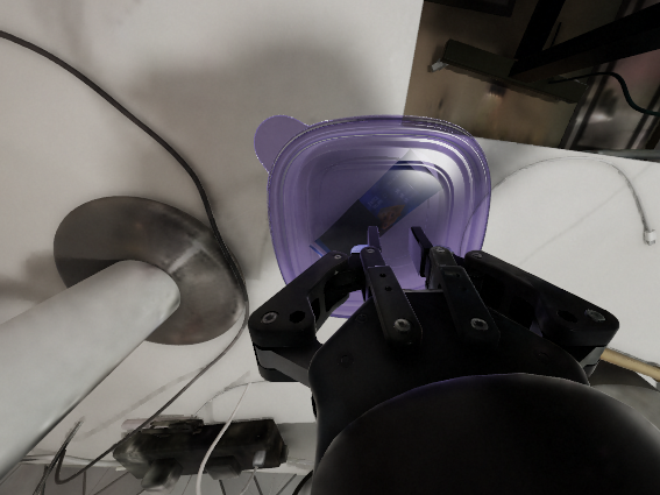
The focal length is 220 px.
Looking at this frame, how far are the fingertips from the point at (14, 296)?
44.9 centimetres
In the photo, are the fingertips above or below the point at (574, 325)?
above
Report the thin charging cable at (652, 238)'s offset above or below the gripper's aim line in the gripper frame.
2.9 centimetres down
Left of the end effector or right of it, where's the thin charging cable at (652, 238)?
right
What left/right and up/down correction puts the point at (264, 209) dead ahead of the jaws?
12.3 centimetres to the left, 0.5 centimetres up
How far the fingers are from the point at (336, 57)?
15.2 centimetres
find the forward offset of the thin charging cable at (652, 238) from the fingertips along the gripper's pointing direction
5.8 centimetres
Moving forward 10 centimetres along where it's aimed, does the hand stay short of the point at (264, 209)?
no
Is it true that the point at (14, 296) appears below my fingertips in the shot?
yes
